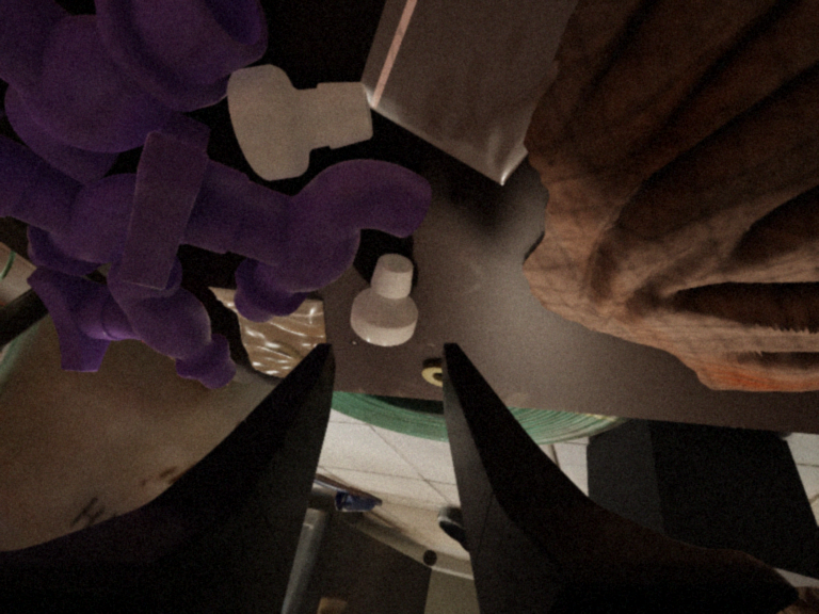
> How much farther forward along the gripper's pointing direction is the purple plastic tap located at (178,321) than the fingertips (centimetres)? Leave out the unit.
3.9
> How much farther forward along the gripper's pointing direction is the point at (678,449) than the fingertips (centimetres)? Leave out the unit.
13.3
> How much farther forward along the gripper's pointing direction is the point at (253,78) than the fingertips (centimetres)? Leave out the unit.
0.9
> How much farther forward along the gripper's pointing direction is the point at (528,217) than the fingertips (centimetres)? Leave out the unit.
2.0
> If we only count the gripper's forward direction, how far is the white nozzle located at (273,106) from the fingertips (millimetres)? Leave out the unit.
5
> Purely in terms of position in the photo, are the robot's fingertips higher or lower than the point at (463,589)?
higher
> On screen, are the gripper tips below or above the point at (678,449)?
above
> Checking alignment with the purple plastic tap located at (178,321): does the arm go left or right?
left
